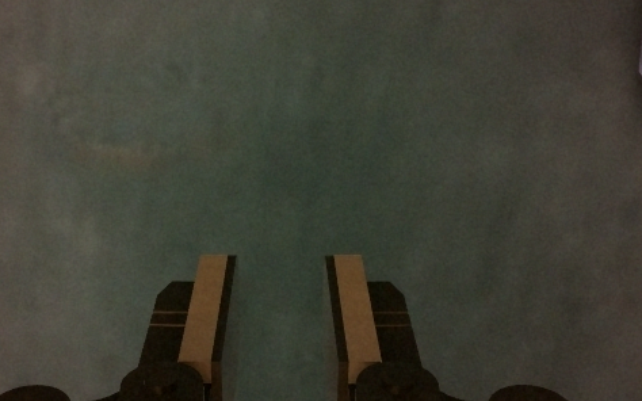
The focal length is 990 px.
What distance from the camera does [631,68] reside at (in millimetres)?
234

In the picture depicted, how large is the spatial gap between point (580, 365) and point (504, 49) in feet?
0.303

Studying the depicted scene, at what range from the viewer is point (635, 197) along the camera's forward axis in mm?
248

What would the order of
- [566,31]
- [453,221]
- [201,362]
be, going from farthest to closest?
[453,221] → [566,31] → [201,362]

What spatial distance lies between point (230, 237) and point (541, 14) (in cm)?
9.2

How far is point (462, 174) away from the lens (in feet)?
0.801

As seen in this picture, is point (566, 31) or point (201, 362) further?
point (566, 31)

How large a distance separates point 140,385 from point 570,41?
0.448 feet

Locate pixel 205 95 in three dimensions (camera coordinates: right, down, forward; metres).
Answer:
(-0.027, -0.025, 0.233)

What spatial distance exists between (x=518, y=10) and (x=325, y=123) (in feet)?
0.168

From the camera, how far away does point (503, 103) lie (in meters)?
0.236

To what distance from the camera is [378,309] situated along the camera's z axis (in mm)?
172

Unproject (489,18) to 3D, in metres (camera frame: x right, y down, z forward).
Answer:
(0.038, -0.041, 0.227)

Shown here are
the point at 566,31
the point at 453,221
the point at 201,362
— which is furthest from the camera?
the point at 453,221

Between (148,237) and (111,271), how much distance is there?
0.046 feet

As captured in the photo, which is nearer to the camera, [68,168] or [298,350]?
[68,168]

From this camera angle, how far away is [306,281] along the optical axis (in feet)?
0.839

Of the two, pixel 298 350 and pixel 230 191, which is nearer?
pixel 230 191

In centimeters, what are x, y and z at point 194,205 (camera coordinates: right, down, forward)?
(-3.1, 0.1, 24.5)

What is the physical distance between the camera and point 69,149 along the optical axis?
0.238m

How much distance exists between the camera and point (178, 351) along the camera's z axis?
0.159 metres

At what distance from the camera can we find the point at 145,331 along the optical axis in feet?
0.855

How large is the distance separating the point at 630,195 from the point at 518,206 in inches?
1.09
